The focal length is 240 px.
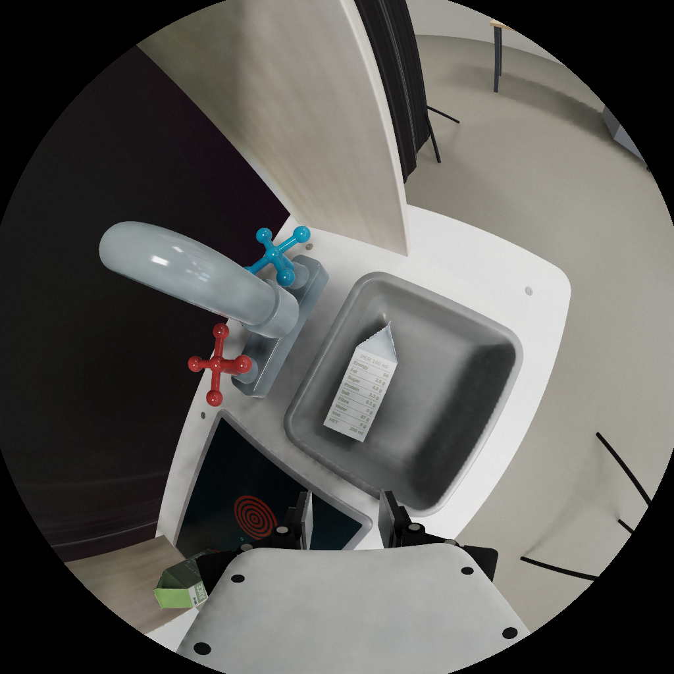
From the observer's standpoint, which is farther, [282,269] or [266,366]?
[266,366]

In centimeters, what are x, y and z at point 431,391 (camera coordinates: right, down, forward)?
(8.9, 5.2, 21.5)

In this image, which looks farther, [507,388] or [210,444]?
[210,444]

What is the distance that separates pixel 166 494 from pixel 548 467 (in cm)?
123.3

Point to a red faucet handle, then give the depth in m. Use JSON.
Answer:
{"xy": [212, 399], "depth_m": 0.148}

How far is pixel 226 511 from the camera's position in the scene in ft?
0.633

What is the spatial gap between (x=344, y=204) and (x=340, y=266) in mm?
60

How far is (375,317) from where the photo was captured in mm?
240

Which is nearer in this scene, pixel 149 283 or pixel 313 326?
pixel 149 283

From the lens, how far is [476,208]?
96.3 centimetres

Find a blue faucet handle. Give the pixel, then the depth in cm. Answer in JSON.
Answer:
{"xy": [285, 274], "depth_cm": 14.7}

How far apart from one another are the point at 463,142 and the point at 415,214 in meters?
1.591

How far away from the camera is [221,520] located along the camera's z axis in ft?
0.631

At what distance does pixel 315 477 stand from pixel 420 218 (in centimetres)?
24.1

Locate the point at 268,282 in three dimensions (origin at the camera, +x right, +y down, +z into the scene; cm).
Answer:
(-2.7, -2.2, 9.2)

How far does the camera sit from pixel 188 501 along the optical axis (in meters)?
0.211

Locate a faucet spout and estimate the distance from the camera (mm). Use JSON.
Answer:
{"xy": [186, 266], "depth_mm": 55}

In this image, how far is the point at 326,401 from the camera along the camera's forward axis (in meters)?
0.234

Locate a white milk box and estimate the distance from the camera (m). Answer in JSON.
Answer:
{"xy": [376, 367], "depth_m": 0.199}

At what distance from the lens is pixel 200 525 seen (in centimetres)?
20.0

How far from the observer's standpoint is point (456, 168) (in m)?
1.038
